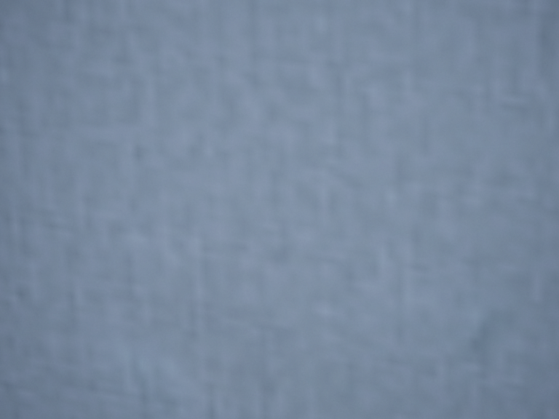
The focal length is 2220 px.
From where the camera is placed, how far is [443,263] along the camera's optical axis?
36.41 inches

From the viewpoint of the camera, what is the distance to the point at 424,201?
3.007 feet

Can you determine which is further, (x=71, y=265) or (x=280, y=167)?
(x=71, y=265)

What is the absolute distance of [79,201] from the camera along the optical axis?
3.222 ft

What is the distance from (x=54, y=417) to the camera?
3.397 ft

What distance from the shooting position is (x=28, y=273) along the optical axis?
100.8 cm

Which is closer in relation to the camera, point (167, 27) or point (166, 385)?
point (167, 27)

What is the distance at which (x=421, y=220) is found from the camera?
3.021 feet

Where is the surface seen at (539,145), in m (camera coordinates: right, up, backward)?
(0.104, 0.026, -0.887)

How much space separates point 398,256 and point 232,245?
7.6 centimetres

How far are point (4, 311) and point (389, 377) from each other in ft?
0.62

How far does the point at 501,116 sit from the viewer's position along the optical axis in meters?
0.89

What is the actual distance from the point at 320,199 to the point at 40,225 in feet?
0.46

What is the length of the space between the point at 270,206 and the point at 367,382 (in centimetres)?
8.9

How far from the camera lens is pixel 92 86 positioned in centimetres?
95.6

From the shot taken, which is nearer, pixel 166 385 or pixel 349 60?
pixel 349 60

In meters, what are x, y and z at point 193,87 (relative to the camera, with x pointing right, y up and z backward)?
(-0.036, 0.052, -0.937)

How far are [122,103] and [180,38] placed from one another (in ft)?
0.14

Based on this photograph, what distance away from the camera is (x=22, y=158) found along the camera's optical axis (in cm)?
98.4

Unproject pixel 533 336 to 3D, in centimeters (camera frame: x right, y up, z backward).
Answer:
(10.6, -5.3, -92.2)

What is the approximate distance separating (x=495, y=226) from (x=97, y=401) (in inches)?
8.75
